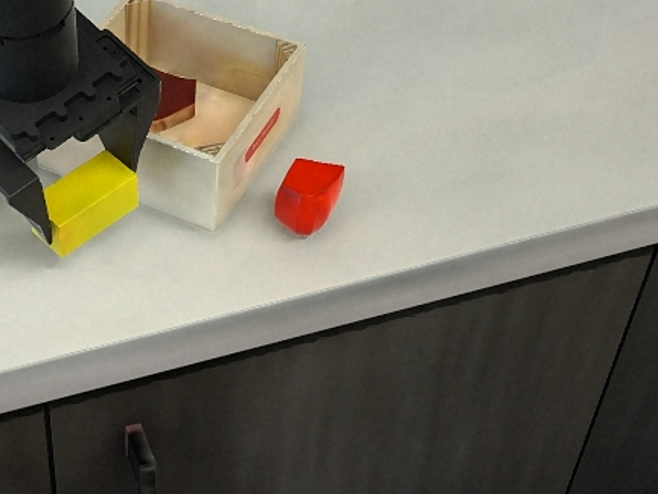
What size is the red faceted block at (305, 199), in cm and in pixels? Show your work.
Real size: about 4.6 cm
Edges: (290, 229), (324, 163)
Apparent size = sqrt((324 - 290)^2 + (229 - 163)^2) = 74 px
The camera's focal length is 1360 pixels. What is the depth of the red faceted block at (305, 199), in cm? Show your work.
Depth = focal length * real size / apparent size = 1360 * 4.6 / 74 = 84.5 cm
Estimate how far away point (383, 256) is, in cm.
84.3
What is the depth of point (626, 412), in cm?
107.4
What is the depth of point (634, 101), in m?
0.948
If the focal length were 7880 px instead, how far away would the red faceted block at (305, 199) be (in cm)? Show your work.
Depth = focal length * real size / apparent size = 7880 * 4.6 / 74 = 489.8 cm
